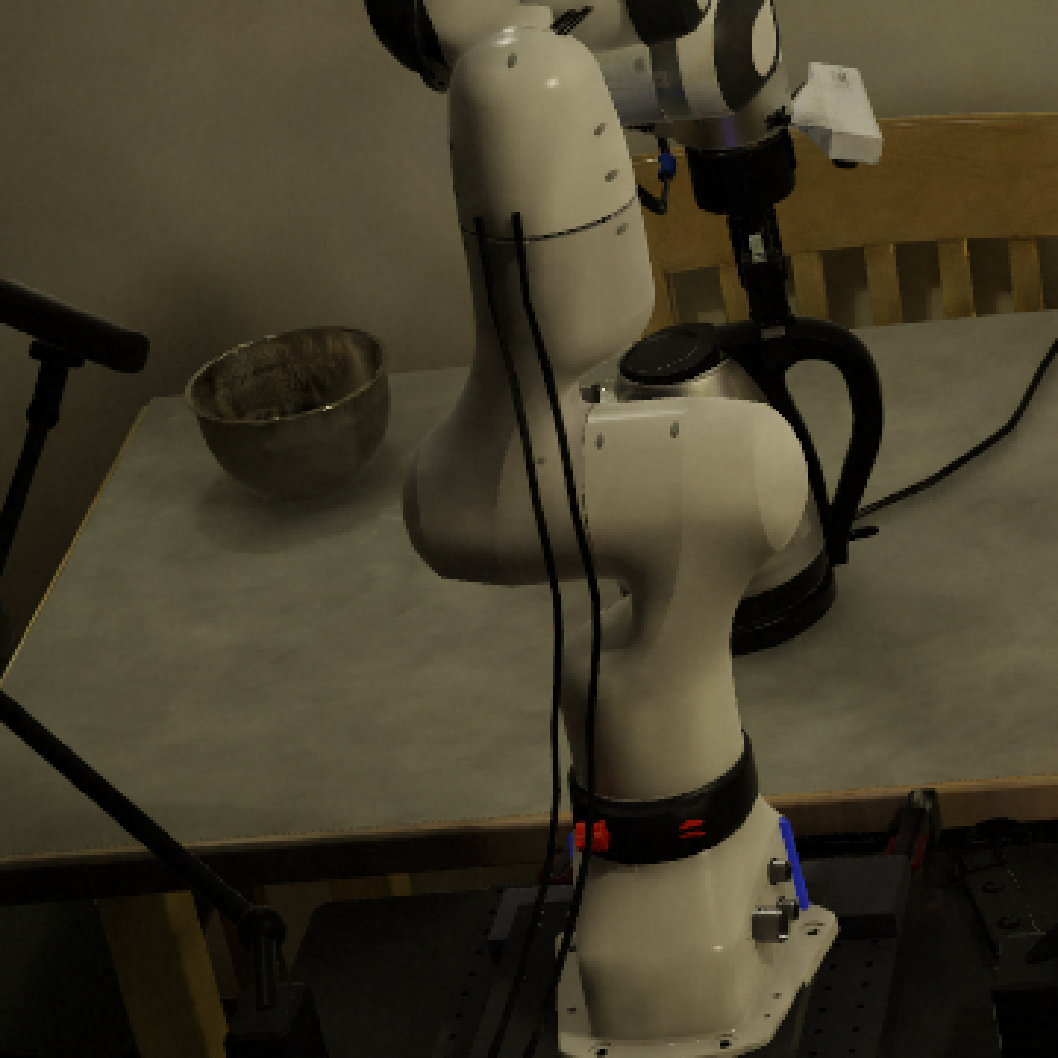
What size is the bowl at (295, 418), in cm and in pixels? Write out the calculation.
True size ≈ 15.7 cm
Edge pixels: (193, 414), (390, 414)
Apparent size = 390 − 193 = 197 px
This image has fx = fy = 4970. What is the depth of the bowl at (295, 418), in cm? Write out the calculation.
Distance = focal length × true size ÷ apparent size = 4970 × 15.7 ÷ 197 = 396.1 cm
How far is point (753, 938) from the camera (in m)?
3.159
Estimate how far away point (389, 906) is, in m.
3.480
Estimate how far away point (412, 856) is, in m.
3.522
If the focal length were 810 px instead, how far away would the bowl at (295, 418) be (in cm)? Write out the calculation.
Distance = focal length × true size ÷ apparent size = 810 × 15.7 ÷ 197 = 64.6 cm
